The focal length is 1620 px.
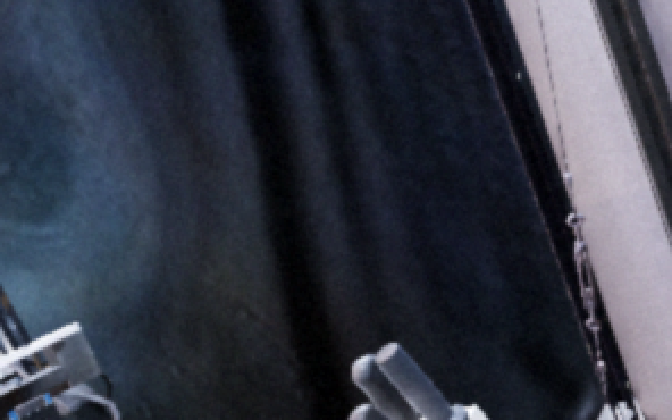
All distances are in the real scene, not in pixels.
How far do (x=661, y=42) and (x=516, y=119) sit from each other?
1.910 ft

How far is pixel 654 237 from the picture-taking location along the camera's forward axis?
0.980 meters

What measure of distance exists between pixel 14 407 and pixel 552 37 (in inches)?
22.53

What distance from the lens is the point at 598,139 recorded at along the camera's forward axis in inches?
43.01

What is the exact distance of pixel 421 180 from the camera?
1.384 meters

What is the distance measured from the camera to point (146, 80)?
4.704ft

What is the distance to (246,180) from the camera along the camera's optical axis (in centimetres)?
141.1

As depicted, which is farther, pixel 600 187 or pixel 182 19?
pixel 182 19

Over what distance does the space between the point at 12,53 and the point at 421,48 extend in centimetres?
35.7

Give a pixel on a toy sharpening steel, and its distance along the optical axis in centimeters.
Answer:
(437, 418), 78.7 centimeters

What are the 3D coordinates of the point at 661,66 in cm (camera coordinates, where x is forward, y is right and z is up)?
(78.7, 15.9, 7.0)

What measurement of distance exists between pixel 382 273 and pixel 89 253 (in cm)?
29.8

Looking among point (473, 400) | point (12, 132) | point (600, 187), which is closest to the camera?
point (600, 187)

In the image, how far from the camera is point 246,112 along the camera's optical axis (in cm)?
140.4

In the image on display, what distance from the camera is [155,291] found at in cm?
146.2

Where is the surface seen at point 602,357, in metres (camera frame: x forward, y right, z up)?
(1.352, 0.224, -0.124)

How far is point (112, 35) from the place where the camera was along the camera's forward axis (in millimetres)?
1426

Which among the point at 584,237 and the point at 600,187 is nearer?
the point at 600,187
